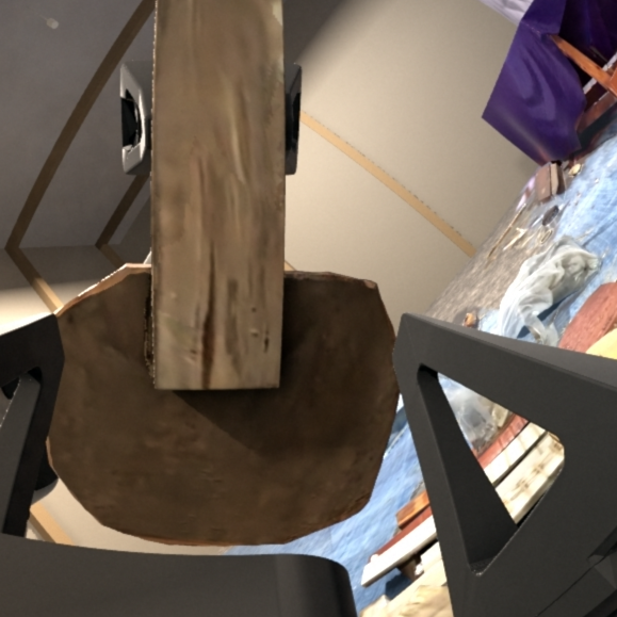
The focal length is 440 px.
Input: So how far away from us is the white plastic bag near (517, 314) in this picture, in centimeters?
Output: That's 106.9cm.
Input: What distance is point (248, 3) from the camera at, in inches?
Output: 6.2in or so.
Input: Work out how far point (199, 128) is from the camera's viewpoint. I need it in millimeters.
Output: 166mm.
